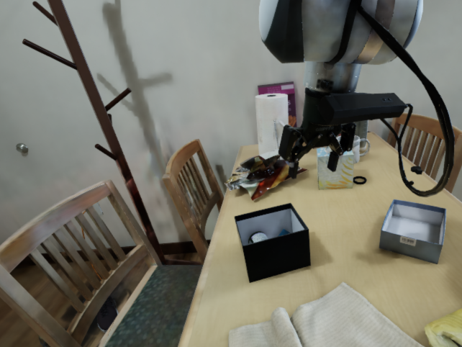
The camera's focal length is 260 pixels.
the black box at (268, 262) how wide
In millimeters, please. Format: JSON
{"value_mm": 152}
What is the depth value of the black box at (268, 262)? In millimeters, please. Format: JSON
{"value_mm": 583}
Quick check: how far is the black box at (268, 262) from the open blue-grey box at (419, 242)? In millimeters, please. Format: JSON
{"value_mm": 340}
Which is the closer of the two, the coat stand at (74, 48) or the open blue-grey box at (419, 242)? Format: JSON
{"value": "open blue-grey box"}
